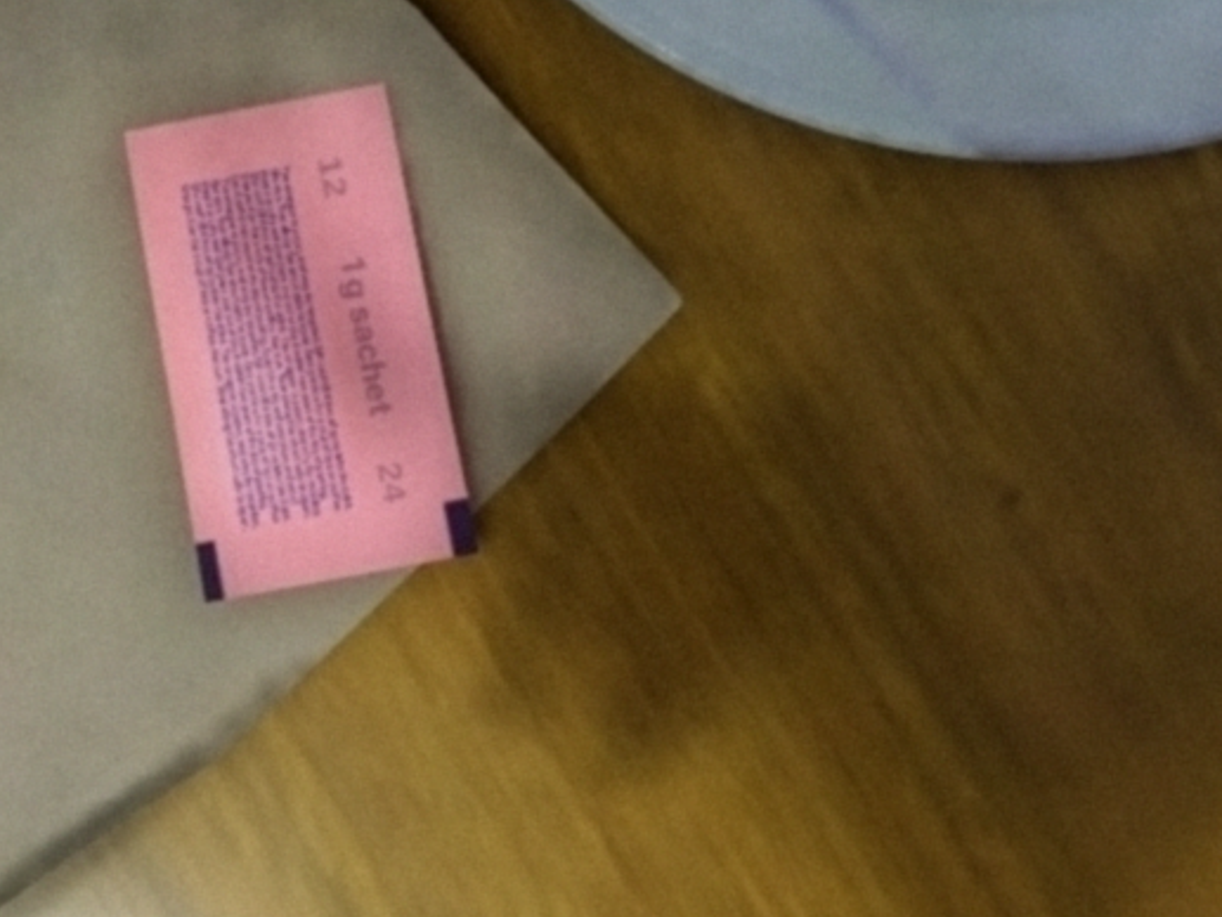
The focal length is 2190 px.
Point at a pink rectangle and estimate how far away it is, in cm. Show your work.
Position in the image: (317, 313)
Edges: (254, 106), (342, 578)
Size in pixels = sqrt((342 - 254)^2 + (578 - 106)^2) = 480 px
Actual size ≈ 6.1 cm
Distance = focal length * actual size / size in pixels = 2190 * 6.1 / 480 = 27.8 cm
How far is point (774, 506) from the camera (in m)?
0.28
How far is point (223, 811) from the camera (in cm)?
28.0
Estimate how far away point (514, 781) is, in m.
0.28
